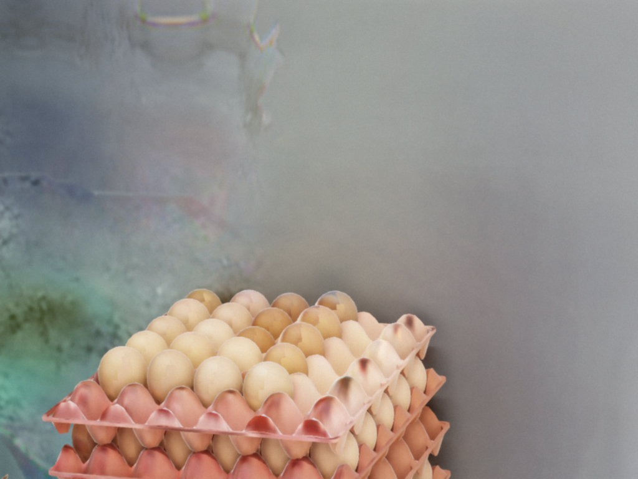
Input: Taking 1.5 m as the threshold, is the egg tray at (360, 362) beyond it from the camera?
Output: Yep.
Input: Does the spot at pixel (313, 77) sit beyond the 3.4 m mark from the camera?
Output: Nope.
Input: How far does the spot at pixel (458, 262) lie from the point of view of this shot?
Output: 2.17 m or so.
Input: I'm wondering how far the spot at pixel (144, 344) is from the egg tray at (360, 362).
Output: roughly 0.20 m
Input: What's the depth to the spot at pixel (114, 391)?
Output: Roughly 2.04 m from the viewpoint.
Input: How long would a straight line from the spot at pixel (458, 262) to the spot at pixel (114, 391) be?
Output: My estimate is 0.36 m.
